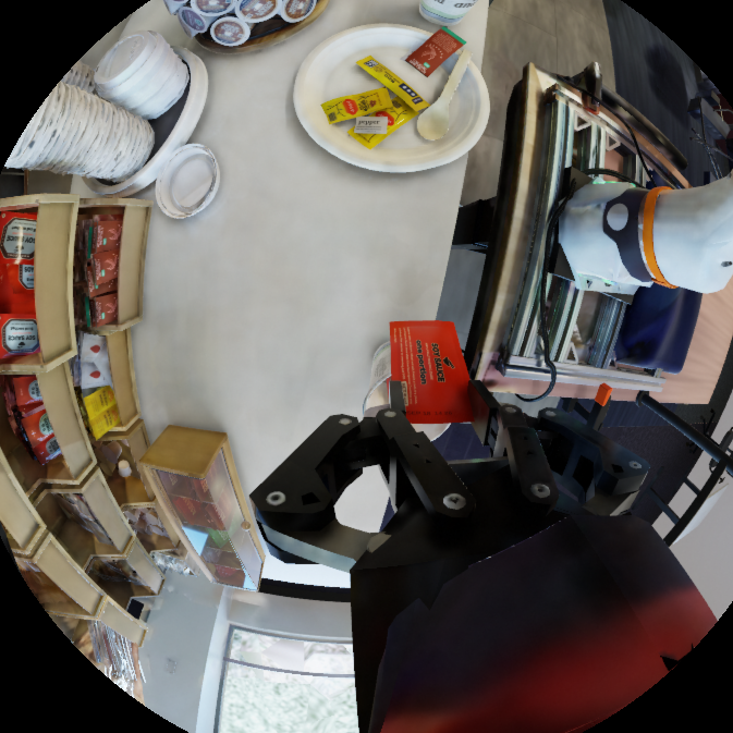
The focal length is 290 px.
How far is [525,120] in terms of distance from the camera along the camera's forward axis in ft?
0.95

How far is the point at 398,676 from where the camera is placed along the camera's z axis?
0.03 metres

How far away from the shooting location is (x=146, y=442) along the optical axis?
15.89 inches

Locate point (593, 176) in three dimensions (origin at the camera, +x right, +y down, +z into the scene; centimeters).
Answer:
(34.9, -29.5, 28.9)

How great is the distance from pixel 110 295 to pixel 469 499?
41.7 cm

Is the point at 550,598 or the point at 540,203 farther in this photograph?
the point at 540,203

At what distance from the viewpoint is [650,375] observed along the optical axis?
45.4 centimetres

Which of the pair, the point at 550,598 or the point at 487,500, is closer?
the point at 550,598

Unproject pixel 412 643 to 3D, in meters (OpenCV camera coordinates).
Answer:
(0.006, 0.040, 0.029)

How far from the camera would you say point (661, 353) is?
15.84 inches

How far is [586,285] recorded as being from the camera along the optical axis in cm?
34.0

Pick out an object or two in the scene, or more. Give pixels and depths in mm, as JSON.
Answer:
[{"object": "red sachet", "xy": [436, 362], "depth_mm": 174}, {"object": "white paper plate", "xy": [411, 150], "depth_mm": 261}, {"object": "round white holder", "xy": [176, 136], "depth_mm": 214}, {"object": "wooden box", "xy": [191, 488], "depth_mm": 327}]

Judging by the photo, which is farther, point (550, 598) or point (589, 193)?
point (589, 193)

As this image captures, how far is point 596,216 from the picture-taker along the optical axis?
0.24 m

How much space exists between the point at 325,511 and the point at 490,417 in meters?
0.09

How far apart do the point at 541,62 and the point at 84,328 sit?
1.96 m

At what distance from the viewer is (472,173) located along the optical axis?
0.98 m

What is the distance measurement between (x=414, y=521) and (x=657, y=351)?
26.53 inches
